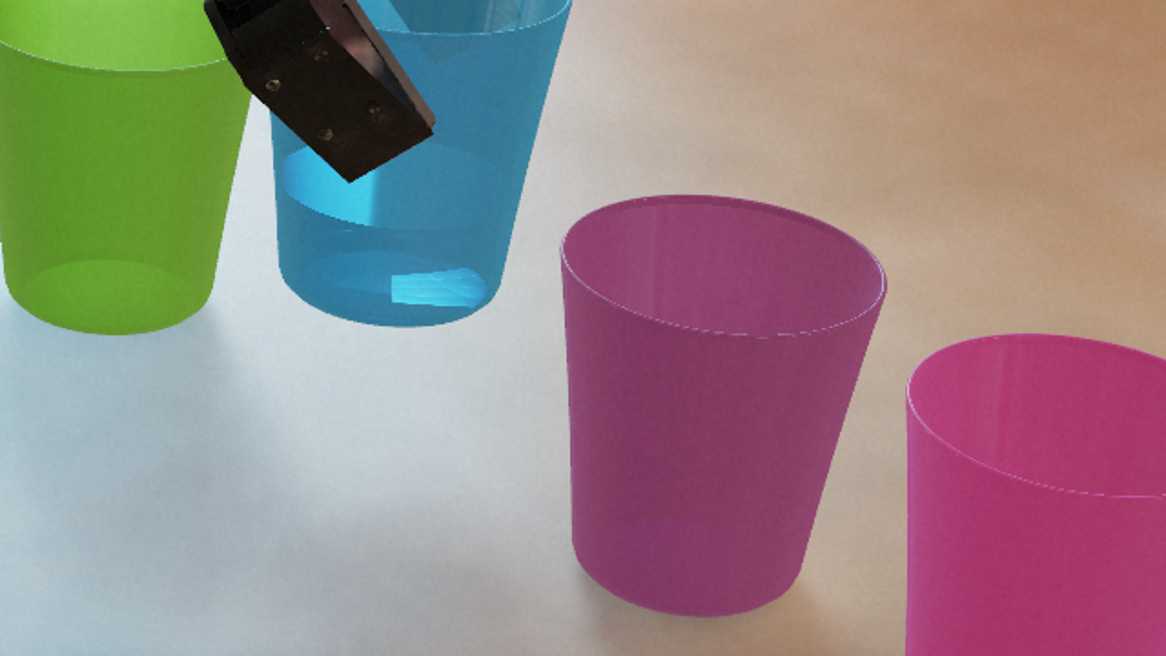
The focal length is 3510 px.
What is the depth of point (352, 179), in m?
0.850
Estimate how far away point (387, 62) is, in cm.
83.6
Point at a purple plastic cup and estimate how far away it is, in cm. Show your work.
Location: (726, 307)
Endpoints: (723, 196), (723, 615)
Span in pixels = 615 - 196 = 419 px
True span ≈ 10.6 cm
Depth = focal length * true span / span in pixels = 3510 * 10.6 / 419 = 88.8 cm
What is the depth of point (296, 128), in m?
0.838
